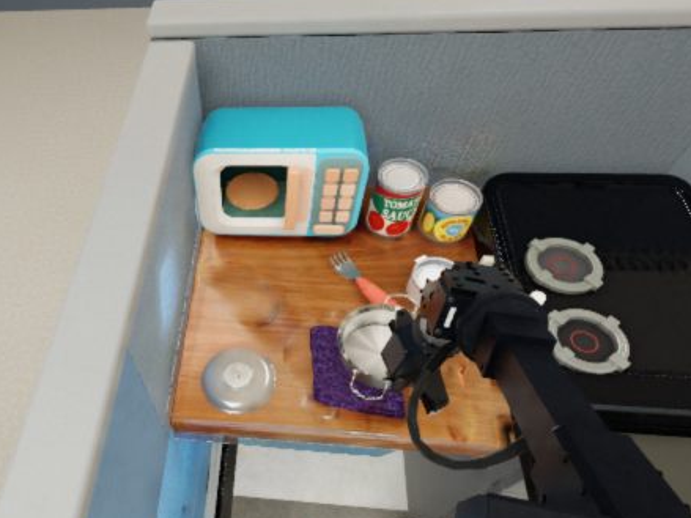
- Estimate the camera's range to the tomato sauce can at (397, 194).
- 697 mm.
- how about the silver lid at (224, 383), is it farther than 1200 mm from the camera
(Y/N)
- N.
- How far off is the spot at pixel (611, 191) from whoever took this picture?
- 804 mm.
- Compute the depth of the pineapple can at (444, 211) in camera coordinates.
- 721 mm.
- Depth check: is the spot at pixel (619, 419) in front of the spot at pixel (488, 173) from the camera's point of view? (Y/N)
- Y.
